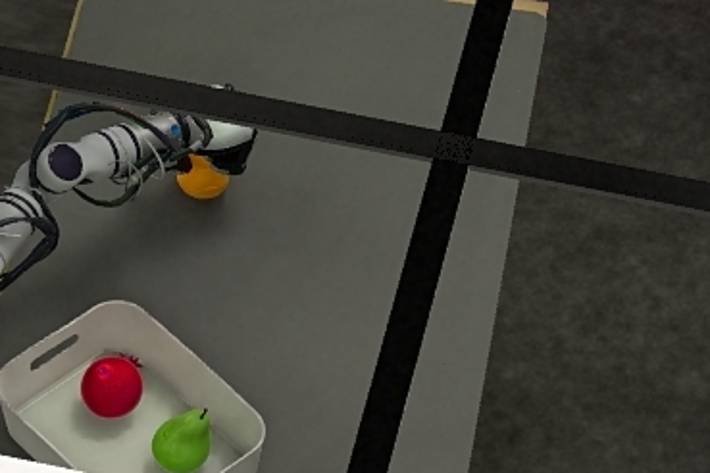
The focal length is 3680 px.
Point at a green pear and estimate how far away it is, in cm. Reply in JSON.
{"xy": [189, 445], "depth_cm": 436.0}
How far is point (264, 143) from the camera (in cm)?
472.3
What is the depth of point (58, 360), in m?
4.460
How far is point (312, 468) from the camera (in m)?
4.424
